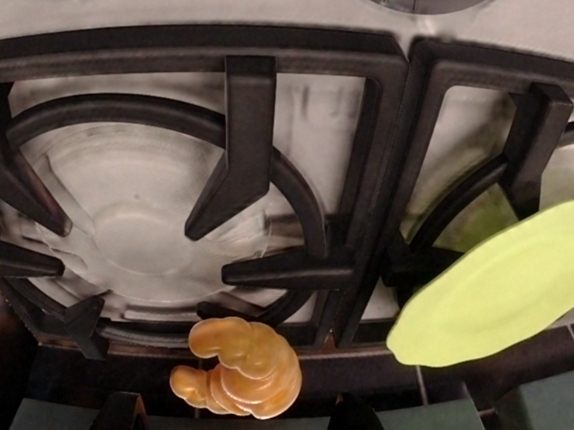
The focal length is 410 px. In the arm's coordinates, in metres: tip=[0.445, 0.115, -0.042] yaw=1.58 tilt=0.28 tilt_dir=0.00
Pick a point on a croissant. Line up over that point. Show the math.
Croissant: pixel (246, 367)
Going straight down, the gripper lands at: (240, 361)
Offset right in the picture ≈ 0.002 m
Offset up in the picture ≈ -0.003 m
Picture right, in the arm's axes = (cos(yaw), sin(yaw)) = (cos(1.58), sin(1.58)) = (-0.009, 1.000)
Picture up, in the arm's axes = (-sin(yaw), cos(yaw)) = (-1.000, -0.009)
Move = offset right * picture right + offset up * picture up = 0.002 * (-0.009, 1.000) + (-0.003) * (-1.000, -0.009) = (0.003, 0.002) m
Goal = tip + move = (0.445, 0.115) + (0.003, 0.002) = (0.448, 0.117) m
Distance to move = sqrt(0.003^2 + 0.002^2) = 0.004 m
Lined up already (within 0.02 m)? 0.004 < 0.02, so yes
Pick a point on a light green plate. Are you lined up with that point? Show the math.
Light green plate: pixel (477, 312)
Going straight down, the gripper lands at: (240, 361)
Offset right in the picture ≈ 0.088 m
Offset up in the picture ≈ 0.001 m
Picture right, in the arm's axes = (cos(yaw), sin(yaw)) = (cos(1.58), sin(1.58)) = (-0.009, 1.000)
Picture up, in the arm's axes = (-sin(yaw), cos(yaw)) = (-1.000, -0.009)
Move = offset right * picture right + offset up * picture up = 0.088 * (-0.009, 1.000) + 0.001 * (-1.000, -0.009) = (-0.002, 0.088) m
Goal = tip + move = (0.445, 0.115) + (-0.002, 0.088) = (0.443, 0.203) m
Distance to move = sqrt((-0.002)^2 + 0.088^2) = 0.088 m
Lined up (within 0.02 m)? 0.088 >= 0.02, so no
